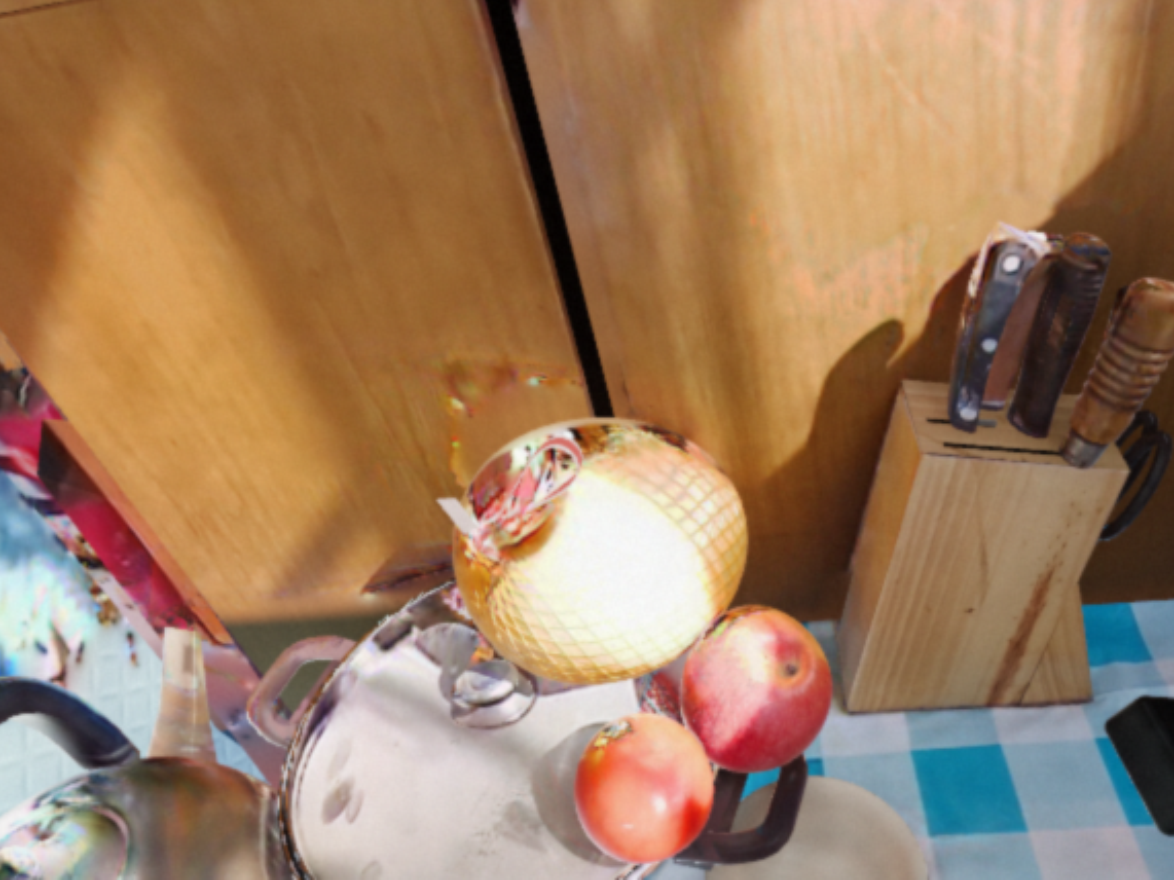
how long is the knife at pixel (1127,342)

0.106 m

The red tomato width?

0.067 m

Tell me how wide the round yellow ball is.

0.159 m

I'd like the distance from the camera to the dark brown handled utensil at pixel (1055,354).

0.454 m

